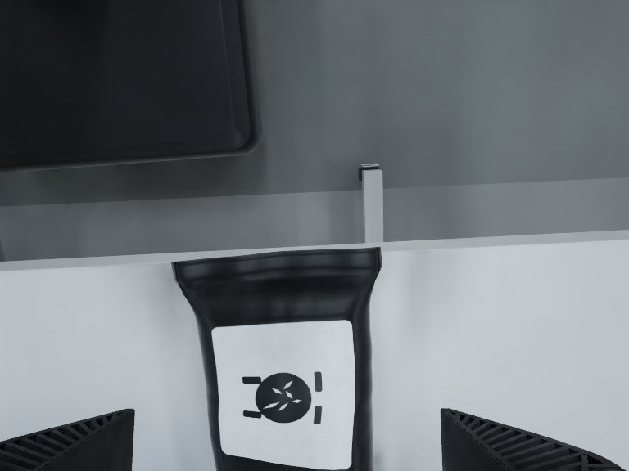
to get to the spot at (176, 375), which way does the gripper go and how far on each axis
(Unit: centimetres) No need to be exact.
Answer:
6 cm left / 1 cm up / 4 cm forward.
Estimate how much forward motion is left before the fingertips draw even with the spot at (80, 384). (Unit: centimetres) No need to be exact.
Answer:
4 cm.
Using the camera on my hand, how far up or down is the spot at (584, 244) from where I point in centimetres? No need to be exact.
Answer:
7 cm up.
